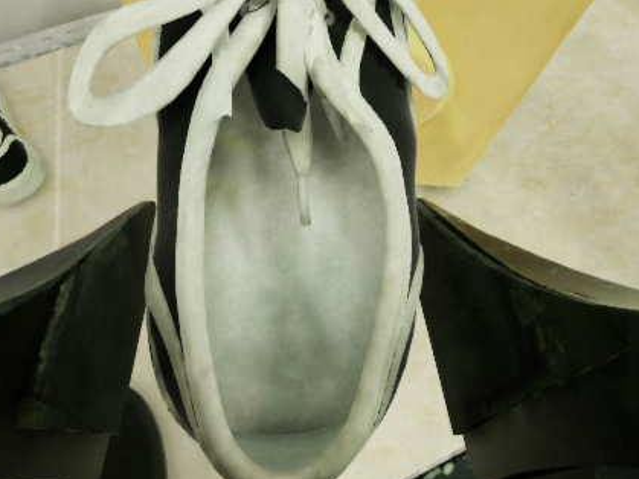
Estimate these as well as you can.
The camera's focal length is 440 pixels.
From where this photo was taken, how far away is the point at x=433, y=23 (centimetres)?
33.0 centimetres

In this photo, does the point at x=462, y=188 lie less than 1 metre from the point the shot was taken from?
yes

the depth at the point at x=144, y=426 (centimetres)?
41.0 centimetres

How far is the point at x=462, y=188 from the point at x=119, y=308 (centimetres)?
52.5 centimetres

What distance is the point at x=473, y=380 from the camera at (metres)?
0.110 metres

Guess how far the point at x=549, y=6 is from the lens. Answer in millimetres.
315 millimetres

